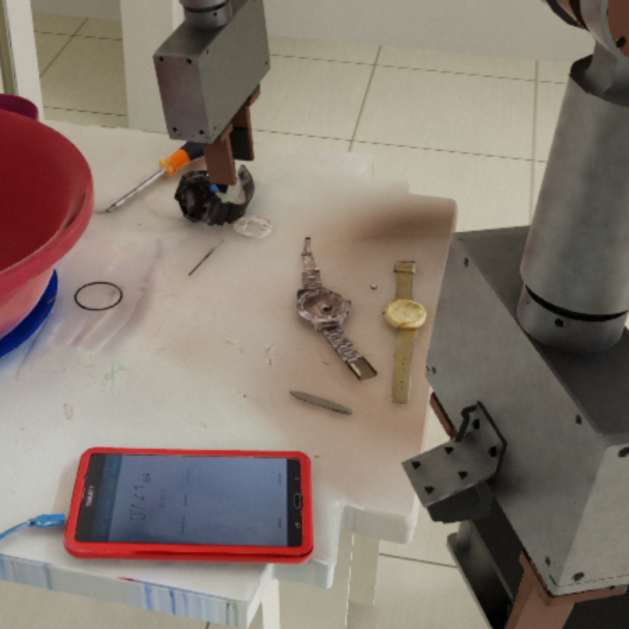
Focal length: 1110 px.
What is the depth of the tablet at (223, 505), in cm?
85.2
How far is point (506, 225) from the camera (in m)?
2.528
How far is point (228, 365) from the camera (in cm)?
100.2
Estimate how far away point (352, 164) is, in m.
1.281
